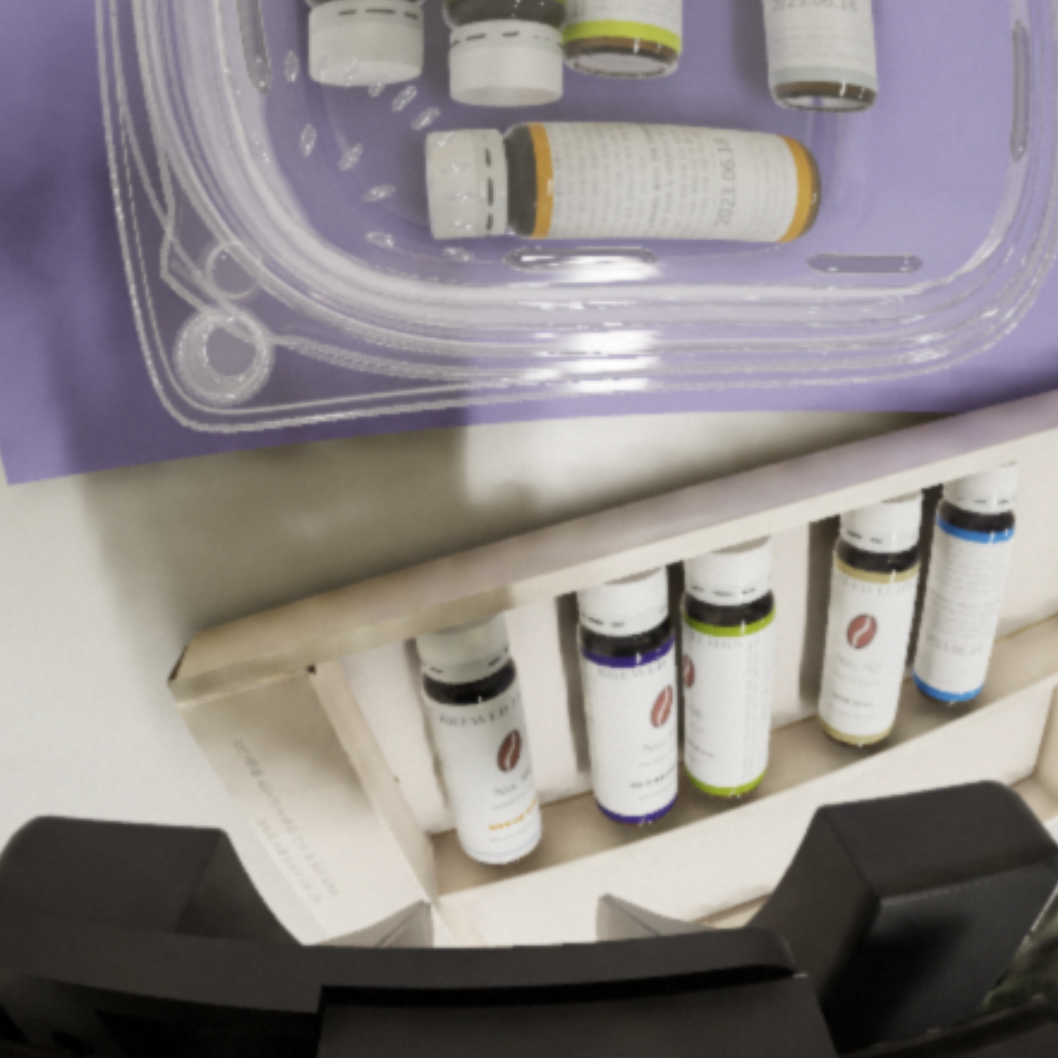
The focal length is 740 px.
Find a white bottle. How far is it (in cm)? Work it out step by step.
Pixel: (484, 764)
Edge pixels: (443, 772), (531, 757)
Apparent size = √((531 - 443)² + (772 - 757)²) = 89 px
Physical size ≈ 2.3 cm
Depth = focal length × physical size / apparent size = 740 × 2.3 / 89 = 19.1 cm
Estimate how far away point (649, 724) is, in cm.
17.7
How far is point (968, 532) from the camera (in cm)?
16.9
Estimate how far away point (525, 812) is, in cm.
18.9
